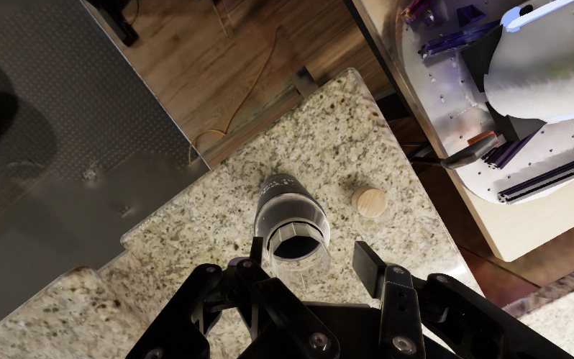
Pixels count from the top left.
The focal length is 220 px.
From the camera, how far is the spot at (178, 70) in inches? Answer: 46.2
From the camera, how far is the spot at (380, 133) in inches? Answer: 14.8
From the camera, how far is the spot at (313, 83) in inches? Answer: 44.5
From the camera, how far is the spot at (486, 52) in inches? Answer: 14.8
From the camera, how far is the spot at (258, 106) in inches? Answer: 48.7
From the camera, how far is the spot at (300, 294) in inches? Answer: 15.8
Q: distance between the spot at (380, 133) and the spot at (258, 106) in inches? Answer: 38.1
